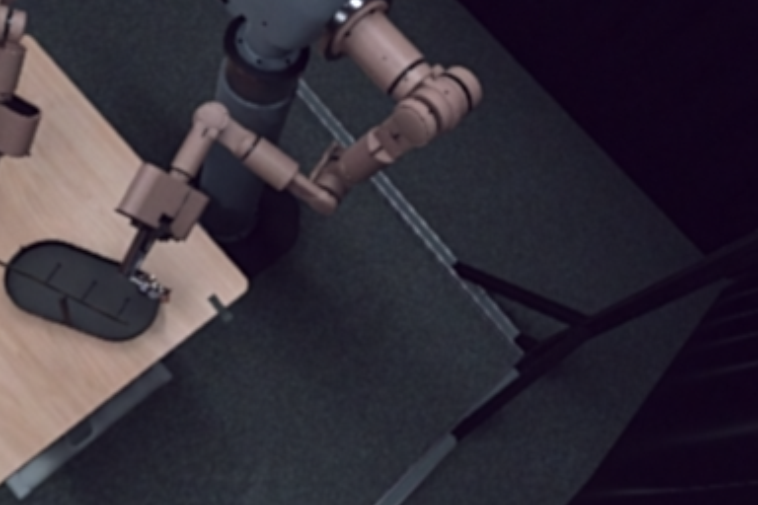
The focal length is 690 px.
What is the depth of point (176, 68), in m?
2.43
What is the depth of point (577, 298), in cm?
259.0
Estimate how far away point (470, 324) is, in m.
2.39
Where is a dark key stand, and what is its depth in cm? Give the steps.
Pixel: (70, 269)
Edges: (61, 325), (90, 250)
Size in pixels = sqrt((90 - 61)^2 + (325 - 250)^2) = 80 px
Physical size: about 16.4 cm
Depth = focal length * physical size / size in pixels = 690 * 16.4 / 80 = 141.4 cm
